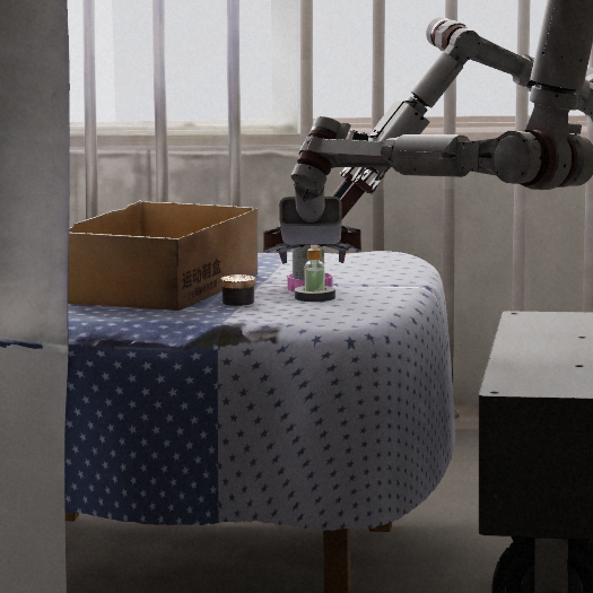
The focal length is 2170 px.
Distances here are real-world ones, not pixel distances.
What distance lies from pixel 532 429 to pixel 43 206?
75.5 cm

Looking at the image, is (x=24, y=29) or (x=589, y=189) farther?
(x=589, y=189)

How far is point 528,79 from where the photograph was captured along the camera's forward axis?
3318 millimetres

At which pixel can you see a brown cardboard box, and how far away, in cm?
(134,245), 316.7 cm

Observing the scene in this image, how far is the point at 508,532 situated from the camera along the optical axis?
2.91 metres

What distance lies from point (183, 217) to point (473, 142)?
2.804 feet

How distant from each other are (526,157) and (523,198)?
1.59 metres

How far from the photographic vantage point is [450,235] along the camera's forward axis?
4.24 m

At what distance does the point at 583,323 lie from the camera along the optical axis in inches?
130.52

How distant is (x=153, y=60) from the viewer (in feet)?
13.71

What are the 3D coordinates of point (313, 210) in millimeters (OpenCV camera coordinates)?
(23, -117, 2968)

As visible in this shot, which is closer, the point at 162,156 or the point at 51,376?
the point at 51,376

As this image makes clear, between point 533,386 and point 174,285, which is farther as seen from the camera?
point 174,285

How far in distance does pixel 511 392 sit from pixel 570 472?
132 mm

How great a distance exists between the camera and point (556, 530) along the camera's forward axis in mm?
2899

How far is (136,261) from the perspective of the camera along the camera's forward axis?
124.86 inches

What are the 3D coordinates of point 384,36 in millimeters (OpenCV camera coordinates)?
(170, -501, 4173)

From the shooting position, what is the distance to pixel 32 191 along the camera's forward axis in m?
3.05
